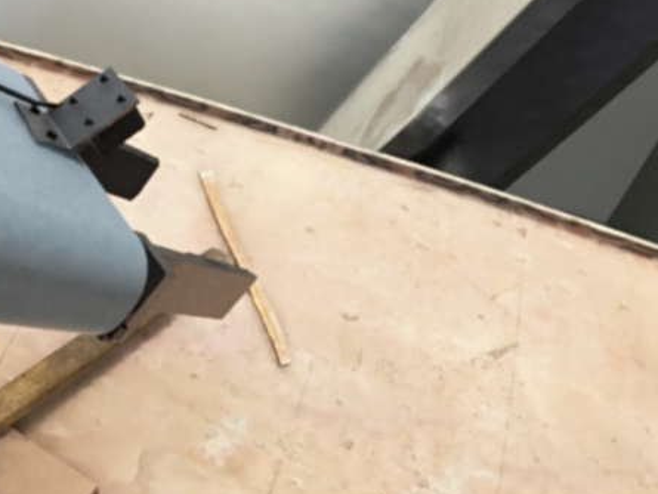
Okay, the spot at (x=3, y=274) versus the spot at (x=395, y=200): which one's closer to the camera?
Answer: the spot at (x=3, y=274)
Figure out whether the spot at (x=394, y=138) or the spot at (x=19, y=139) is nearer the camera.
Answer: the spot at (x=19, y=139)
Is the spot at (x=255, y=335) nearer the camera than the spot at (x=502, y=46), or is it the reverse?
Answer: The spot at (x=255, y=335), it seems.
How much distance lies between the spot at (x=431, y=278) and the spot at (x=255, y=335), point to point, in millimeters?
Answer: I'd say 172 mm.
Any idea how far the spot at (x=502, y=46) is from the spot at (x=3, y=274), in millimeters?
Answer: That's roughly 950 mm.
